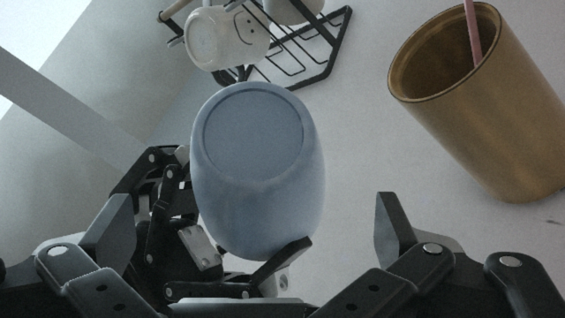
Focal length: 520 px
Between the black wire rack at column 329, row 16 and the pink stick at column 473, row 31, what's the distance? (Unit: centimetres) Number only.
48.2
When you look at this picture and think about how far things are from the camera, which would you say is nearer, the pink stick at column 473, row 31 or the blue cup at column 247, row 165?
blue cup
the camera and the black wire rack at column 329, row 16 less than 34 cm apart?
No
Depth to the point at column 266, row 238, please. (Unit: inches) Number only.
10.5
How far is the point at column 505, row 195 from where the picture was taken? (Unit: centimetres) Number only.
38.4
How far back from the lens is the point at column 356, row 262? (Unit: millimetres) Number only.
475
